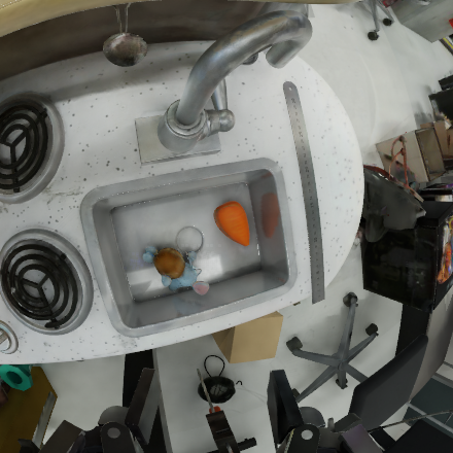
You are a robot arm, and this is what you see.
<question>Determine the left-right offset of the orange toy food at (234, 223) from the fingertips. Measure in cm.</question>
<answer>2.7 centimetres right, roughly.</answer>
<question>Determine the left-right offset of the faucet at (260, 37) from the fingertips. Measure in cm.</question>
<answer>2.4 centimetres right, roughly.</answer>
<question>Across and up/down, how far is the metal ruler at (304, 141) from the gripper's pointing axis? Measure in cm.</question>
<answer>It's 12.4 centimetres right and 13.4 centimetres up in the gripper's frame.</answer>
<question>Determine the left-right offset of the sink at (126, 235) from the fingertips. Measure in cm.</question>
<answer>12.3 centimetres left, roughly.</answer>
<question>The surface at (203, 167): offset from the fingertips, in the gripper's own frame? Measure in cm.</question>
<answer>The TCP reaches the surface at (203, 167) after a tool-frame translation of 1.3 centimetres left, 9.7 centimetres up and 19.9 centimetres forward.</answer>
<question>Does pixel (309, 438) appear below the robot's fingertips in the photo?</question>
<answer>Yes.</answer>
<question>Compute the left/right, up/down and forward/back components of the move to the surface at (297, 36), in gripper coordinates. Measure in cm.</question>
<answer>In the end effector's own frame, reaching the surface at (297, 36) takes a move of 4.7 centimetres right, 18.2 centimetres up and 4.1 centimetres forward.</answer>
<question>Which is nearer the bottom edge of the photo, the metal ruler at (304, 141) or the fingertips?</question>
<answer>The fingertips are closer to the bottom edge than the metal ruler at (304, 141).</answer>
